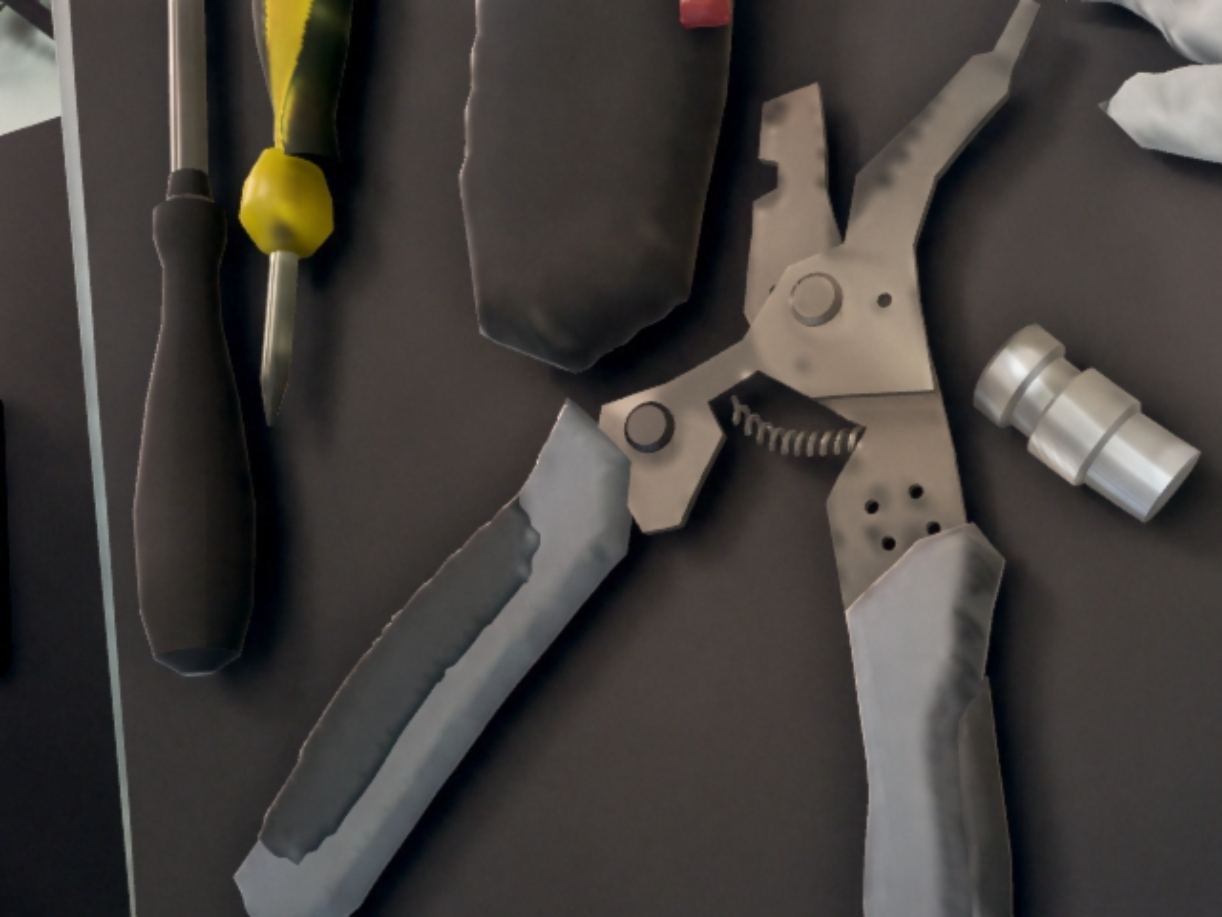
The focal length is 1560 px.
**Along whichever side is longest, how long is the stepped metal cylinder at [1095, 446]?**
approximately 3.5 cm

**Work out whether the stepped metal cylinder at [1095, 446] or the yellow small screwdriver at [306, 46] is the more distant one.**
the yellow small screwdriver

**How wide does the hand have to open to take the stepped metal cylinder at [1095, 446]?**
approximately 1.6 cm

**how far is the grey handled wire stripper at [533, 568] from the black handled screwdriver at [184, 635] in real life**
approximately 6.5 cm

